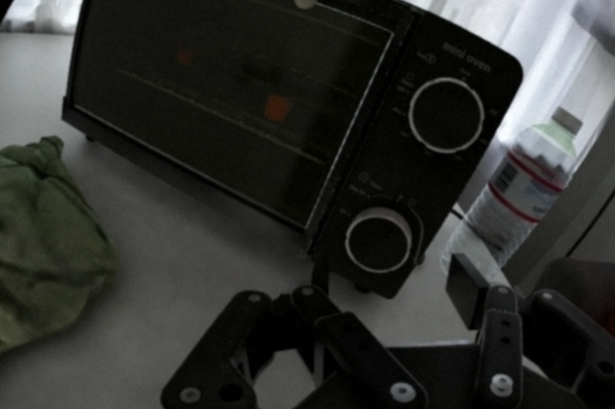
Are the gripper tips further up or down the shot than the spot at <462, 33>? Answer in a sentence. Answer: The gripper tips are further down in the shot.
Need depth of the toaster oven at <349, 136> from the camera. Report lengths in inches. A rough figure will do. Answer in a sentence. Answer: I'd estimate 8 inches.
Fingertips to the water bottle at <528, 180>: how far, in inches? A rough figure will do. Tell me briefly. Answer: Estimated at 6 inches.
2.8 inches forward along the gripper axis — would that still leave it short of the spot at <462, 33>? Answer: No
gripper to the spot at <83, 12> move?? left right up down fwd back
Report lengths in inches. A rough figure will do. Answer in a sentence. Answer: Move 10 inches to the left, 7 inches up and 4 inches forward.
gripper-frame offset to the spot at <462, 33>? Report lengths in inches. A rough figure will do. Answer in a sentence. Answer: The fingertips will meet the spot at <462, 33> after a gripper-frame move of 2 inches to the right, 5 inches up and 1 inch forward.
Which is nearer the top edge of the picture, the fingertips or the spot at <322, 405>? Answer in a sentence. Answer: The fingertips are nearer the top of the picture than the spot at <322, 405>.
